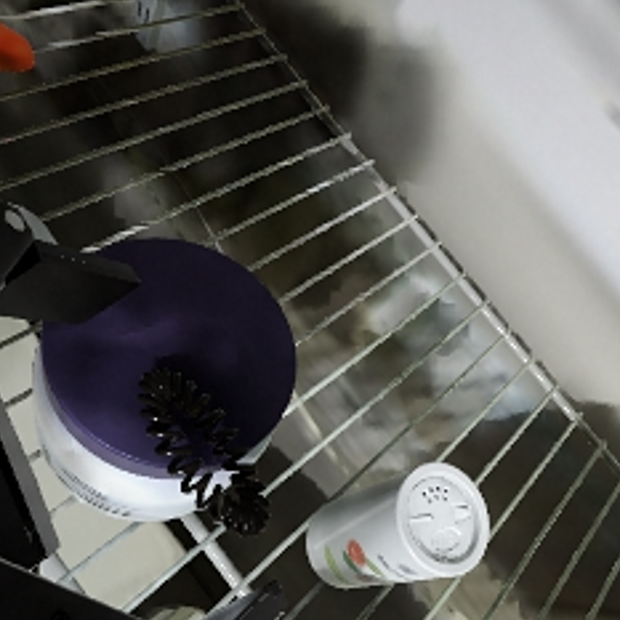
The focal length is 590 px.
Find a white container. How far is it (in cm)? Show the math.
Position in the image: (440, 538)
Opposite edges: (391, 477), (403, 582)
Apparent span = sqrt((403 - 391)**2 + (582 - 477)**2) = 106 px
Real span ~ 4.0 cm
Depth = focal length * real span / apparent span = 590 * 4.0 / 106 = 22.3 cm
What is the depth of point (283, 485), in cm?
87.6
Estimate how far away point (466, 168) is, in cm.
39.9
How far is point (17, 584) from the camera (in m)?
0.076
